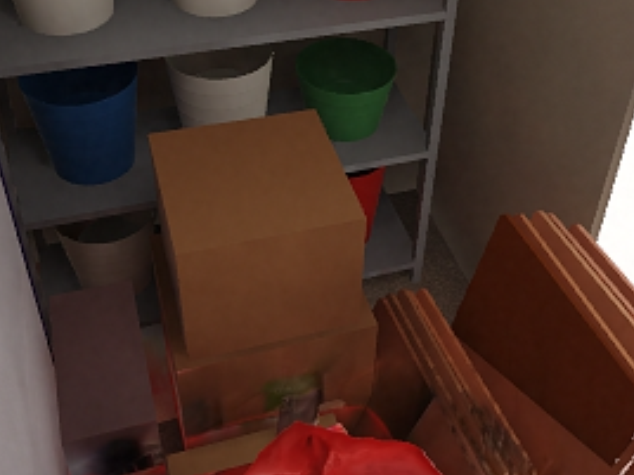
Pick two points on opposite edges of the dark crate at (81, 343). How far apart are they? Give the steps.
Actual size ≈ 19.2 cm
Edges: (59, 411), (151, 395)
Size in pixels = √((151 − 59)² + (411 − 395)²) = 93 px
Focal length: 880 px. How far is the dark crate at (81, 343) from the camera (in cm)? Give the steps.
Distance from the camera = focal length × actual size / size in pixels = 880 × 19.2 / 93 = 181.7 cm
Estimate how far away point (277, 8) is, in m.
2.276
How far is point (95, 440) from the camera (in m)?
1.849
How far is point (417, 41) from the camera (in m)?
2.923
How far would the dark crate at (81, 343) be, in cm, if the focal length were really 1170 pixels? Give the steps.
Distance from the camera = focal length × actual size / size in pixels = 1170 × 19.2 / 93 = 241.5 cm
